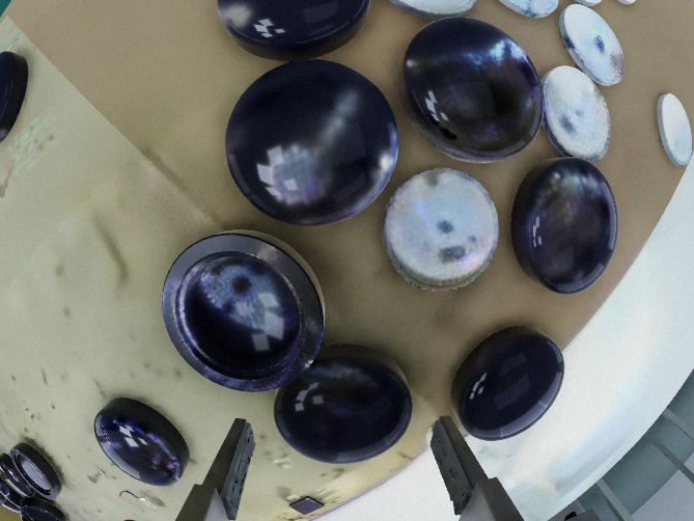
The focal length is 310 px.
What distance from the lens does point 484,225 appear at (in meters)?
0.120

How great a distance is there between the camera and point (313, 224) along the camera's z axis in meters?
0.108

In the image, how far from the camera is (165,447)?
0.125 metres

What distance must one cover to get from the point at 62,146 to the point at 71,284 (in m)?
0.074

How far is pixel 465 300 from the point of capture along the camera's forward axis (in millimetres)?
132

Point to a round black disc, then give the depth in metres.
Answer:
(351,396), 0.116 metres

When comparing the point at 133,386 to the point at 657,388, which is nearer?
the point at 133,386

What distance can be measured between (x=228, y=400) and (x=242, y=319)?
4.8cm

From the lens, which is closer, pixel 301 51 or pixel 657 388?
pixel 301 51

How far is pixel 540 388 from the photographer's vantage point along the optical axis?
0.396 feet

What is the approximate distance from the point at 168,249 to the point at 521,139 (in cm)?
15.2

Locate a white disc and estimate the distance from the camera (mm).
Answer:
[435,247], 121 mm

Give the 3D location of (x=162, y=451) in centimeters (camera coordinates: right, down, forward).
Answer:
(-9.7, 10.2, 12.4)

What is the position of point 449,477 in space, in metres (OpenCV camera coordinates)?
(0.037, 0.076, 0.088)

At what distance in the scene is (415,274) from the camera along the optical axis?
0.123 metres

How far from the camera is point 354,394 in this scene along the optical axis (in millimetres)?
116

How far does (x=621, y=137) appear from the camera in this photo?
12.0 cm

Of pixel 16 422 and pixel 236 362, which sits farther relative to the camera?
pixel 16 422

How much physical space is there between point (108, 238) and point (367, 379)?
0.442ft
